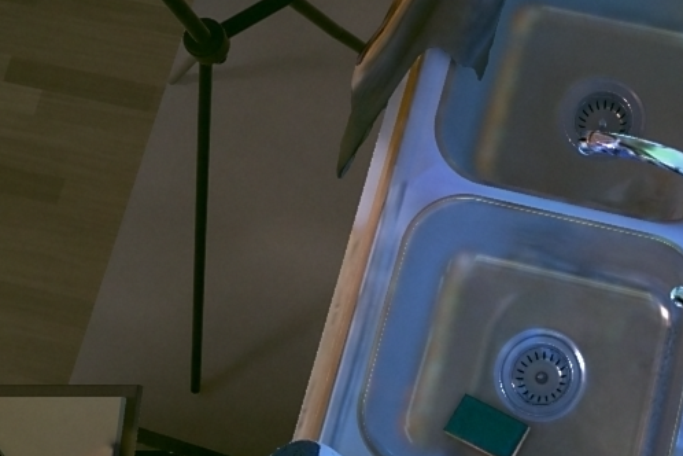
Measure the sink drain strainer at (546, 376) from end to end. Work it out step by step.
Real size ≈ 8.3 cm
Edges: (511, 376), (570, 376)
Apparent size = 570 − 511 = 59 px
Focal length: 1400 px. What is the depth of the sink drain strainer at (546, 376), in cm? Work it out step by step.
Distance from the camera = focal length × real size / apparent size = 1400 × 8.3 / 59 = 196.9 cm
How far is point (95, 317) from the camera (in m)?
2.880
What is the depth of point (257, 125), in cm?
296.8
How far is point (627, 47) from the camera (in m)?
2.088
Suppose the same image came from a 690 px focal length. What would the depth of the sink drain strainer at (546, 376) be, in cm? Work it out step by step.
Distance from the camera = focal length × real size / apparent size = 690 × 8.3 / 59 = 97.1 cm
